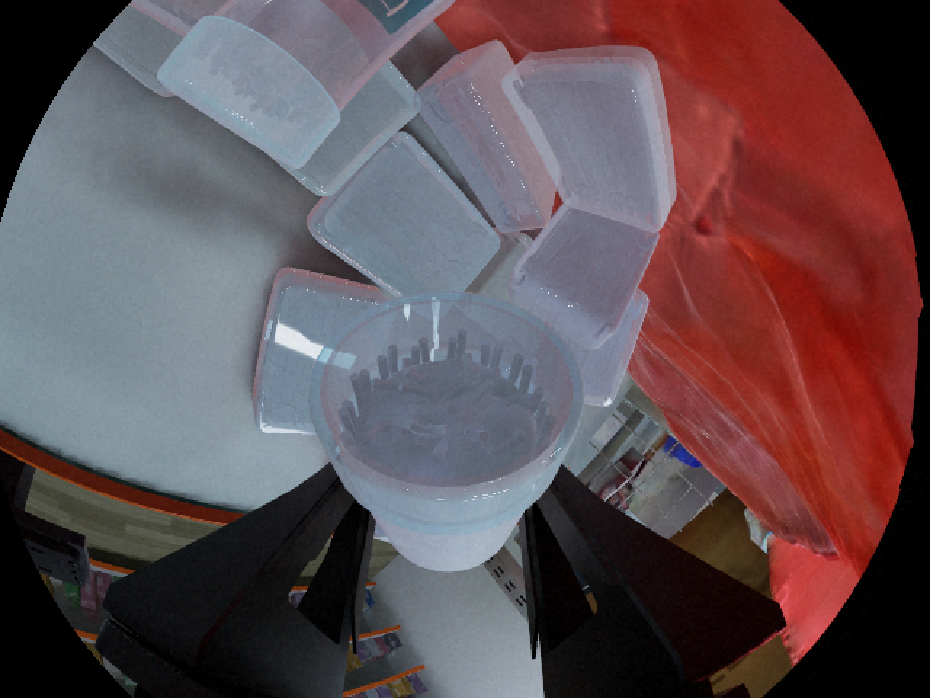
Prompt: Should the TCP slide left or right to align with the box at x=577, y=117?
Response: right

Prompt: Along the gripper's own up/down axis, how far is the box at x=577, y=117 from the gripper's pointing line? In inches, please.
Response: up 4.1

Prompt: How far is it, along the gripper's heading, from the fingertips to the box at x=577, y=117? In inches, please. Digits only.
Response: 1.9

